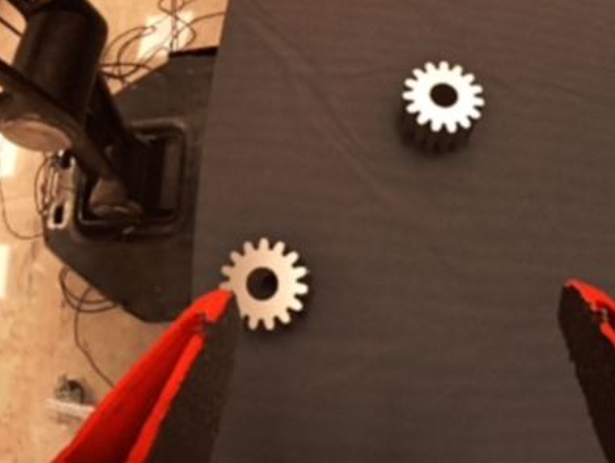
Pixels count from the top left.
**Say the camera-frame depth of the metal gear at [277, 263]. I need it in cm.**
19.9 centimeters

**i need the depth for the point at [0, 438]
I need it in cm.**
115.8 centimeters

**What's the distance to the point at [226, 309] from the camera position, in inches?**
3.7 inches

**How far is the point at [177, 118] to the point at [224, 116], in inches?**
29.1 inches

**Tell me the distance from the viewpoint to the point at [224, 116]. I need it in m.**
0.249 meters

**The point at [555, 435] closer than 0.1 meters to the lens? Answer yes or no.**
no

